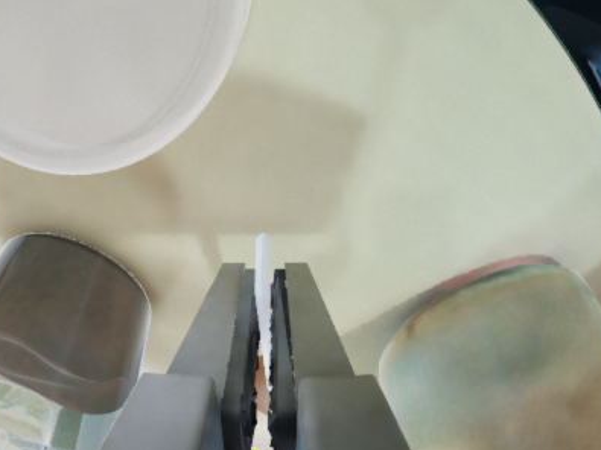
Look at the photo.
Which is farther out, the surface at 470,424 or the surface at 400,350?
surface at 400,350
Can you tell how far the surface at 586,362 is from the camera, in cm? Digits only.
10.1
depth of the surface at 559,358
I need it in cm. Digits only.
10.6
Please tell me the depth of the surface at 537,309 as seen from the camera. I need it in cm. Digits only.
12.3
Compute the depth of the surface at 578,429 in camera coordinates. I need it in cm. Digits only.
8.6
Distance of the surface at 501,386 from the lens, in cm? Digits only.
11.1
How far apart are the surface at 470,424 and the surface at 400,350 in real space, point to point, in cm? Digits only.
5.2
